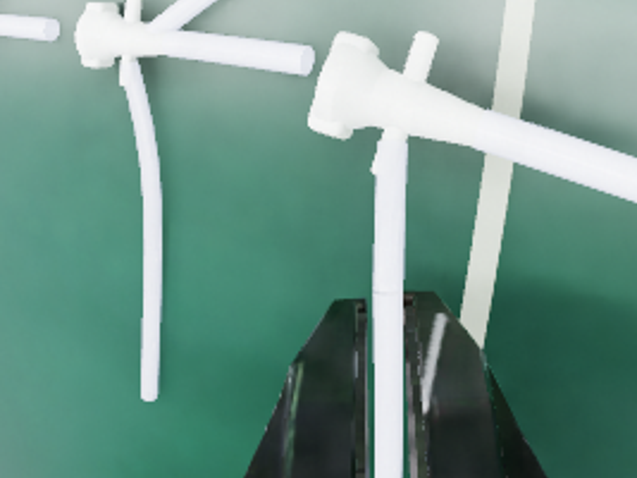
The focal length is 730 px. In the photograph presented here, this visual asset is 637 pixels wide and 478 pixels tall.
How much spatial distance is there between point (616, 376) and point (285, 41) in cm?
8.0

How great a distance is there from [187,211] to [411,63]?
7.1cm

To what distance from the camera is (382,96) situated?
0.288ft

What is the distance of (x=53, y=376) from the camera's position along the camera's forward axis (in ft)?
0.602

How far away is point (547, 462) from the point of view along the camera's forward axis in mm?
119

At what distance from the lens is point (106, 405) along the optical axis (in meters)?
0.174

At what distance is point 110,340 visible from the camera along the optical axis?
0.550 feet

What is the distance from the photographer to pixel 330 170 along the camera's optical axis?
128 millimetres

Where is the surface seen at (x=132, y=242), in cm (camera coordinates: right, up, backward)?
(-4.1, -0.1, -15.7)

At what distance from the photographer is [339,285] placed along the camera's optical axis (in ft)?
0.434

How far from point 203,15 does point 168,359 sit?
74mm

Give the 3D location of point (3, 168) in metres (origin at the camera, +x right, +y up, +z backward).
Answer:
(-0.081, 0.017, -0.176)

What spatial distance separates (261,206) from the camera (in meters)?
0.137

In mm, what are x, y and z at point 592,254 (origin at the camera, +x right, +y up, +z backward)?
(42, -3, -108)

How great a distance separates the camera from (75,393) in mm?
180
